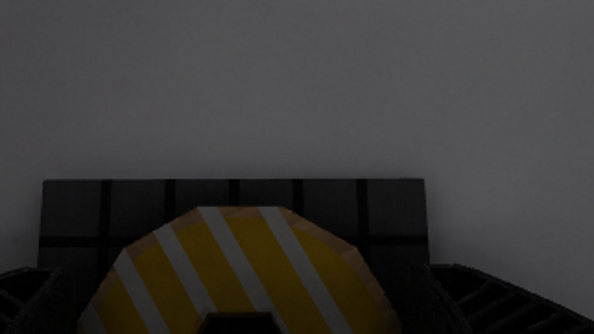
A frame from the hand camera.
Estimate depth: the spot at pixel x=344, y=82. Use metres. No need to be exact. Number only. 0.16
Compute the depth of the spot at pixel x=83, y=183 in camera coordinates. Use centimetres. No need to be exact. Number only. 14
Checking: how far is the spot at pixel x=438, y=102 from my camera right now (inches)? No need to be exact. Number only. 6
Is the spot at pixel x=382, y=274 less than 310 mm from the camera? yes
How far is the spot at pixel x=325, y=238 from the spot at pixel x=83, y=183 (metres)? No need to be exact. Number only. 0.05
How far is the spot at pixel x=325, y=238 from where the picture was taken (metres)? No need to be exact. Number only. 0.13
